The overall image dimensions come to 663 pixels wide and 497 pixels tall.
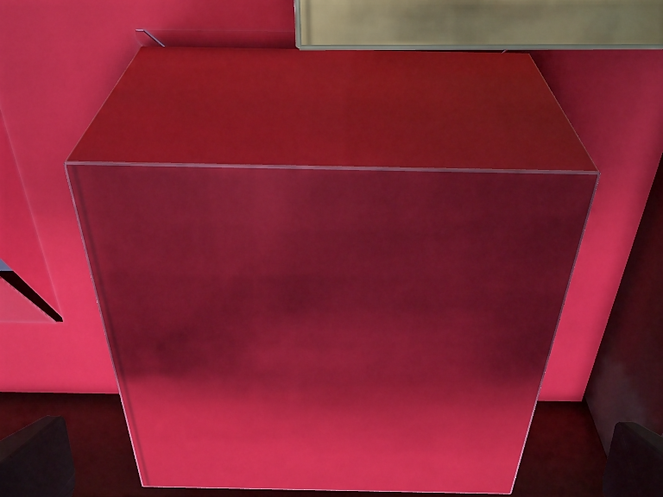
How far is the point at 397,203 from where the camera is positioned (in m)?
0.106

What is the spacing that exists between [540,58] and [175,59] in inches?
2.92

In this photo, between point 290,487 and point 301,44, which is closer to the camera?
point 301,44

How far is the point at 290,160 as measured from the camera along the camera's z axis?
105mm

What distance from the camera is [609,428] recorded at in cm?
19.0

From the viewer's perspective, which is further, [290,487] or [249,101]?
[290,487]

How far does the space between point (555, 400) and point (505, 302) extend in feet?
0.332

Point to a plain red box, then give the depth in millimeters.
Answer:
[301,218], 108 millimeters

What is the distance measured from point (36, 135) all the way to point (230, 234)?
0.072m

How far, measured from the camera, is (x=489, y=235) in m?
0.110

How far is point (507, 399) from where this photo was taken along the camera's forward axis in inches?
5.21

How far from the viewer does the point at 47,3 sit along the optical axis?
0.139 meters

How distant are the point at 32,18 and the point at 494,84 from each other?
0.304 feet

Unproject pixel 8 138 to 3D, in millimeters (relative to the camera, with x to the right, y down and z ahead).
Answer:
(-73, -25, 157)

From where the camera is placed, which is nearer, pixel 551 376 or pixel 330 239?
pixel 330 239

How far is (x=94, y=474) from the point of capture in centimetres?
18.7

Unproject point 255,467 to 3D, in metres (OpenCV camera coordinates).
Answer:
(-0.016, 0.046, 0.145)

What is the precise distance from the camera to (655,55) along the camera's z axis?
14.3cm
